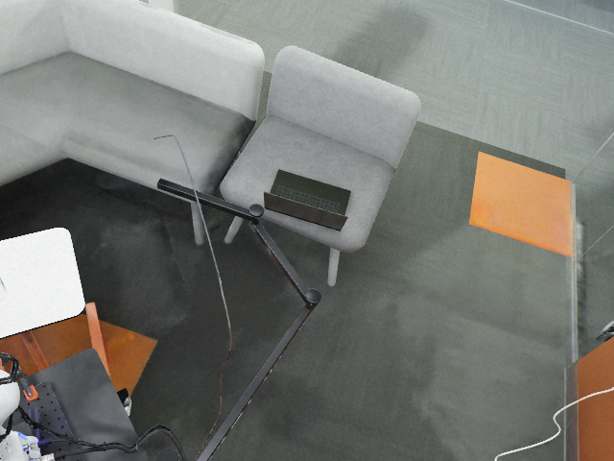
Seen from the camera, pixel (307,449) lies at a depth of 2.24 metres.
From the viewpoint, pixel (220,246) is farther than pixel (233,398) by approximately 0.42 metres.
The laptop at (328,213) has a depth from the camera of 2.13 metres.
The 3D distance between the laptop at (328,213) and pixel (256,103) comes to 0.81 metres.
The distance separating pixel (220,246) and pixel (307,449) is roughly 1.05 metres.
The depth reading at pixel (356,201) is 2.45 metres.
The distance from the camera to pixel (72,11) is 2.52 metres.
